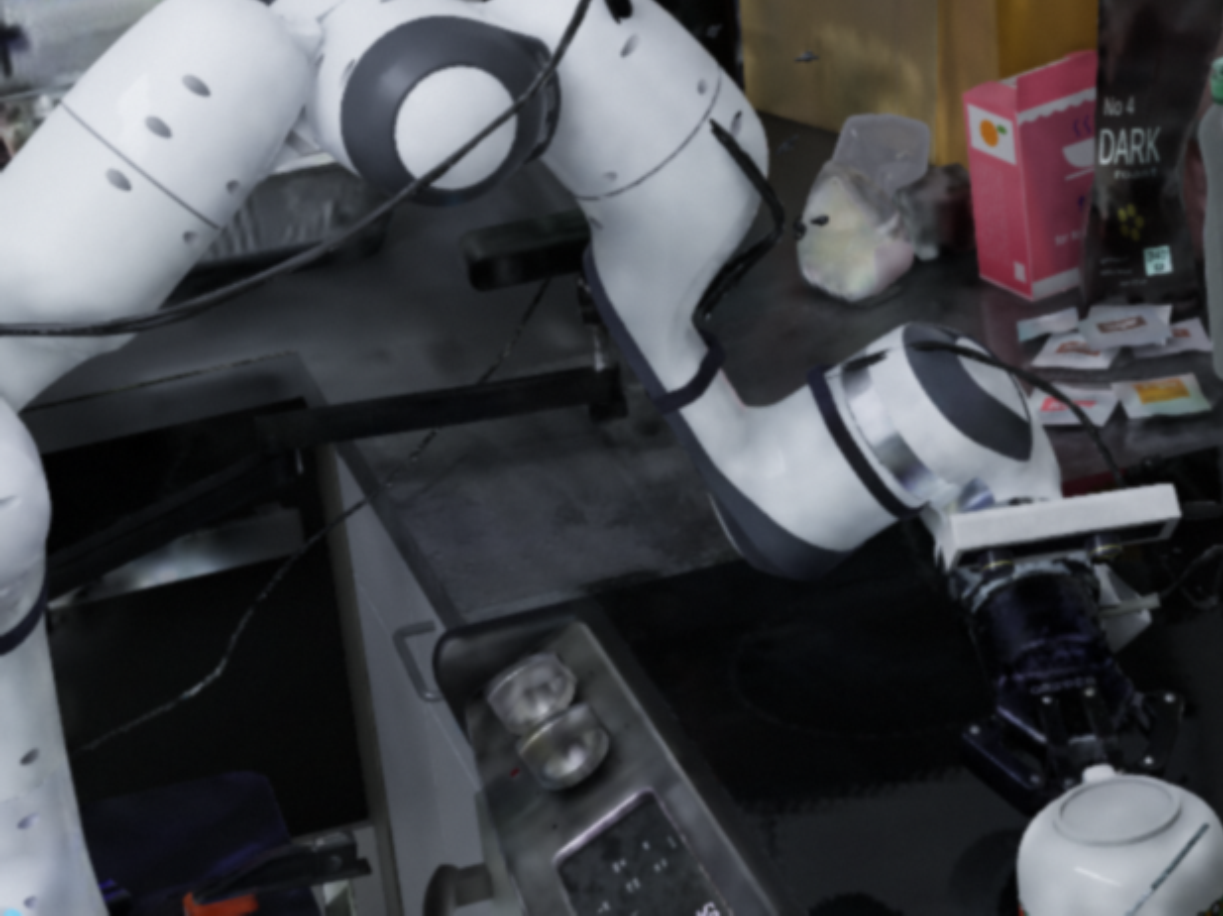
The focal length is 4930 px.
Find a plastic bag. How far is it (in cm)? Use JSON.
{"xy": [869, 250], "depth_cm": 360.3}
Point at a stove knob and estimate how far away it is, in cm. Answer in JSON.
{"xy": [565, 744], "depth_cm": 300.3}
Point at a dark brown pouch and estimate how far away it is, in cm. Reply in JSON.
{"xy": [1146, 256], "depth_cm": 351.7}
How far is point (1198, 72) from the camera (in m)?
3.497
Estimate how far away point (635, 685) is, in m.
3.068
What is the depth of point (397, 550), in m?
3.496
